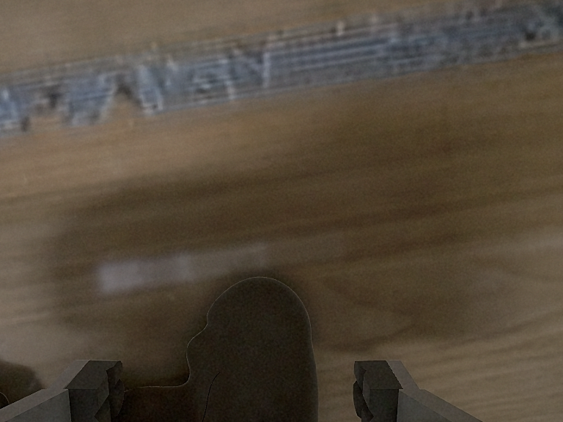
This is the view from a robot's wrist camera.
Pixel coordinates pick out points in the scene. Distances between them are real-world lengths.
1. how far is it the spot at [493, 33] to the spot at [390, 188]
Round it.
6 cm
2. depth from camera for the spot at [493, 33]
Round it.
12 cm
3. Depth of the spot at [81, 117] from the viewer? Round it.
12 cm
4. Given 20 cm, is the spot at [9, 157] nearer the camera than that? (Y/N)
Y
5. How far off is the spot at [390, 188] from whoever took this picture? Round it.
13 cm
